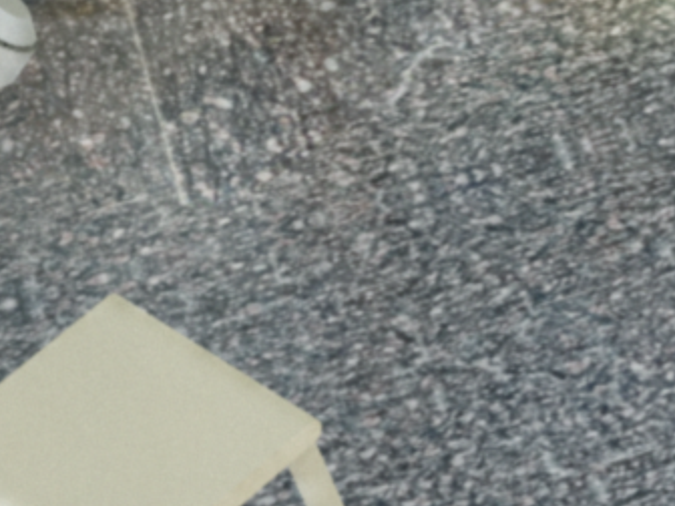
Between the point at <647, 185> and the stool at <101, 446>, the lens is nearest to the stool at <101, 446>.
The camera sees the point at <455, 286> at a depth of 504 centimeters.
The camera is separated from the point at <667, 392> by 483 centimeters.
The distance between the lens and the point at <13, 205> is 531 centimeters.
